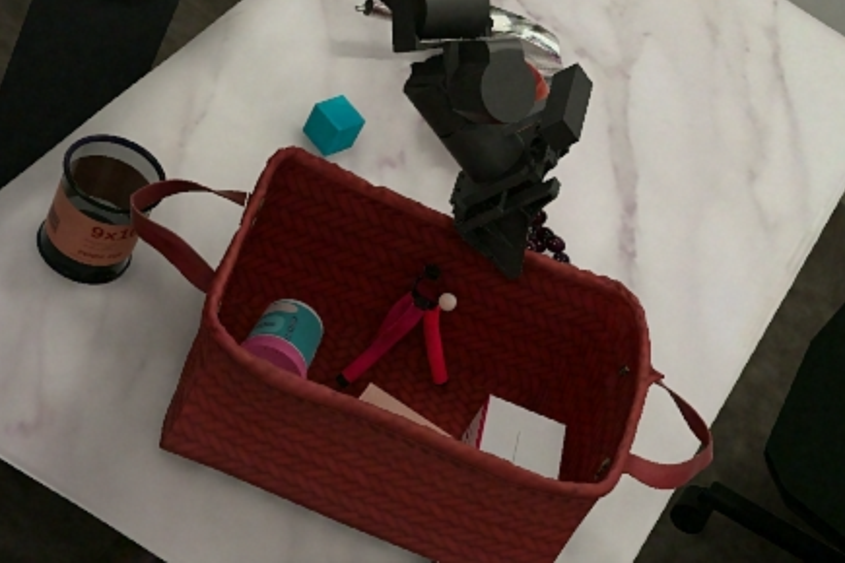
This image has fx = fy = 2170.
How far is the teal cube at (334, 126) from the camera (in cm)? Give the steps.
Actual size ≈ 6.0 cm
Edge pixels: (314, 103), (351, 146)
Apparent size = √((351 - 314)² + (146 - 103)²) = 57 px
Distance = focal length × actual size / apparent size = 2170 × 6.0 / 57 = 228.4 cm
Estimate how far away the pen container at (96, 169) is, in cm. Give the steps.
Actual size ≈ 13.2 cm
Edge pixels: (67, 277), (127, 140)
Apparent size = √((127 - 67)² + (277 - 140)²) = 150 px
Distance = focal length × actual size / apparent size = 2170 × 13.2 / 150 = 191.0 cm
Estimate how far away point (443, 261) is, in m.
1.96
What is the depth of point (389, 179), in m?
2.19
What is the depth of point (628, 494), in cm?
203.1
